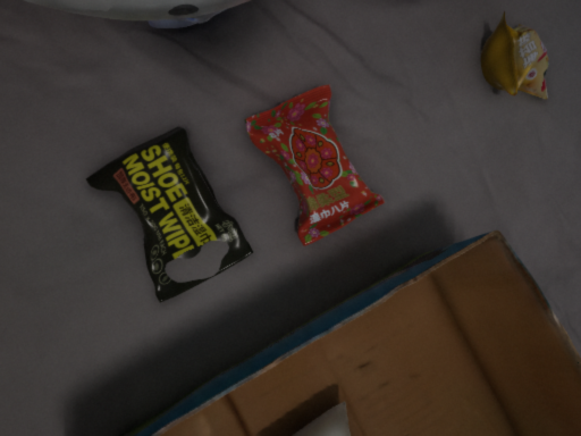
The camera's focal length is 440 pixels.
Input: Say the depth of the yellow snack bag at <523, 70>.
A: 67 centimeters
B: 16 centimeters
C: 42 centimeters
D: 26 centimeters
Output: C
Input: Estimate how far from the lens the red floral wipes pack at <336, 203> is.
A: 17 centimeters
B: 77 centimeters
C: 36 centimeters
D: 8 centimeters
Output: C
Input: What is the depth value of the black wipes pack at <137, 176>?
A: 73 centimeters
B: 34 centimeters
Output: B
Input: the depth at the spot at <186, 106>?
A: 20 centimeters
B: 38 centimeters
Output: B
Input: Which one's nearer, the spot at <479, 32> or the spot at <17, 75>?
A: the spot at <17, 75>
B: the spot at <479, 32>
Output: A
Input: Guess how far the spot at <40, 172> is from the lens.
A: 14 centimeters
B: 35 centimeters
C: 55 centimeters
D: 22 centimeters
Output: B
